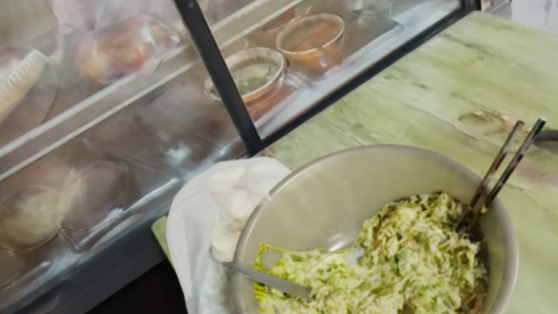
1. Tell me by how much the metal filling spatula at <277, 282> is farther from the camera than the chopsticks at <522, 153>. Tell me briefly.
Estimated 12 cm.
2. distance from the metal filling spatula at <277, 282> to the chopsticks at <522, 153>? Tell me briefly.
Straight line: 31 cm.
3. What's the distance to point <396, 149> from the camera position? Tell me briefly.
Roughly 63 cm.
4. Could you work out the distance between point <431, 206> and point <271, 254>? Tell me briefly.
About 22 cm.
